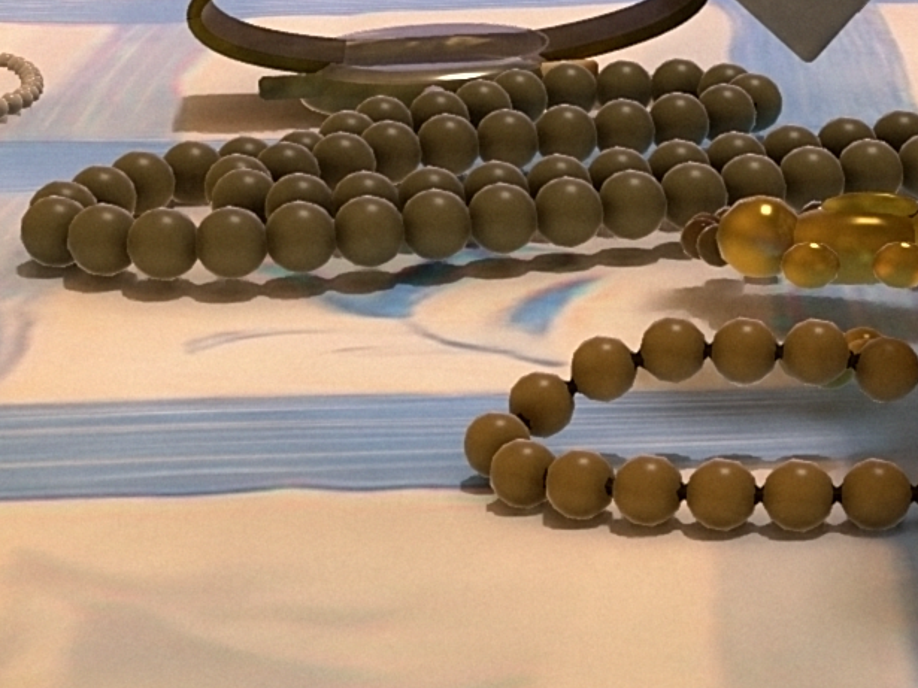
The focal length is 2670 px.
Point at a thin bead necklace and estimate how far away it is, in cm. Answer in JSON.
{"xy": [20, 97], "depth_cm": 40.3}
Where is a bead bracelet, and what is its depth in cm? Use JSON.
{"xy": [772, 229], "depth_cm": 30.2}
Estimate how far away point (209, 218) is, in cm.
31.7
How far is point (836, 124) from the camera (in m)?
0.35
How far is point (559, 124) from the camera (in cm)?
36.4
